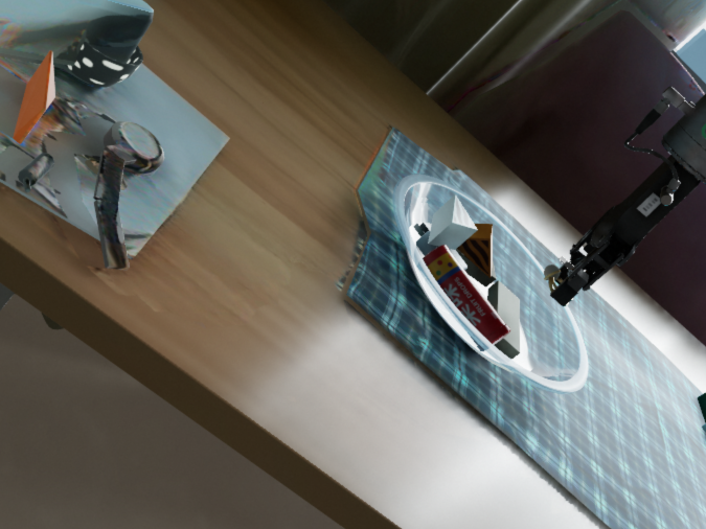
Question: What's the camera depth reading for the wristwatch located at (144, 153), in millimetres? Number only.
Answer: 506

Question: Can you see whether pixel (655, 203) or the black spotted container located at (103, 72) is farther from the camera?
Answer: pixel (655, 203)

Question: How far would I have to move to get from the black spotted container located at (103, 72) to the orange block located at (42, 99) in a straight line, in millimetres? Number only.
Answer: 84

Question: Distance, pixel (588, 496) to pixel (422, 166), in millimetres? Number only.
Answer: 368

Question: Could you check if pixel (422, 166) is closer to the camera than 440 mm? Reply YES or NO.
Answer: NO

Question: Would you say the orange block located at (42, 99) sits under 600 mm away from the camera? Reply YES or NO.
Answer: YES

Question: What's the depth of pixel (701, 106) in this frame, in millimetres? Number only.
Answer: 637

